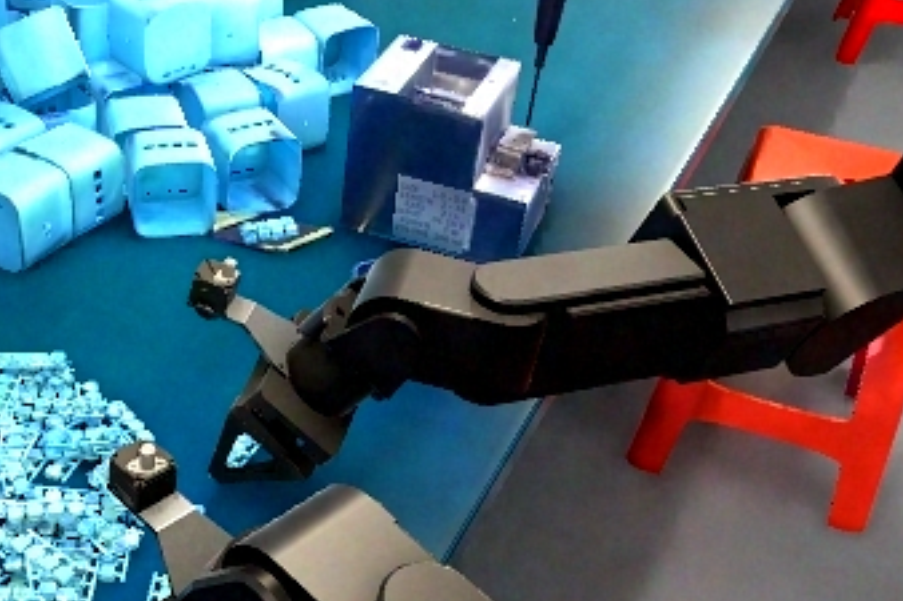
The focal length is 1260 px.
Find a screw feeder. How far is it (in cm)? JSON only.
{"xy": [420, 145], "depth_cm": 108.8}
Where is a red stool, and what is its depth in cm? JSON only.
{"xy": [872, 447], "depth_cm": 184.9}
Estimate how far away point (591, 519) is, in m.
1.921
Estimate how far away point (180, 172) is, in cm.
117.5
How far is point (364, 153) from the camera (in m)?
1.114
